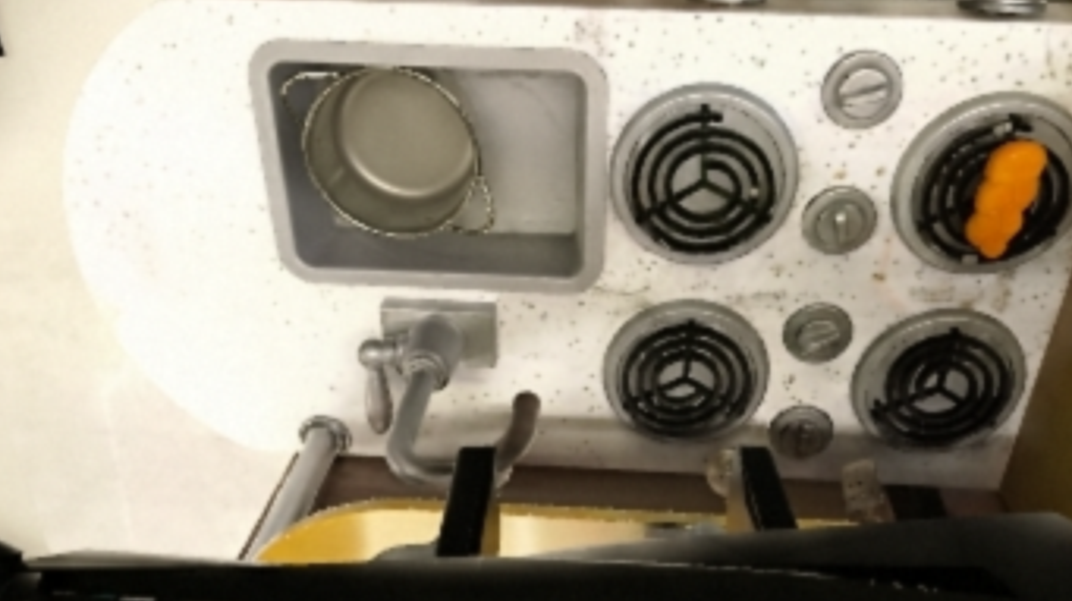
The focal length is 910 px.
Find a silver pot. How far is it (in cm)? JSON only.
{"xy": [375, 140], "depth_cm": 72.5}
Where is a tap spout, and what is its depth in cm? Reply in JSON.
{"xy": [416, 470], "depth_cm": 56.9}
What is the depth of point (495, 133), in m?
0.72
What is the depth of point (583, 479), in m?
0.79
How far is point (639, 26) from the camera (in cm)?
60.5
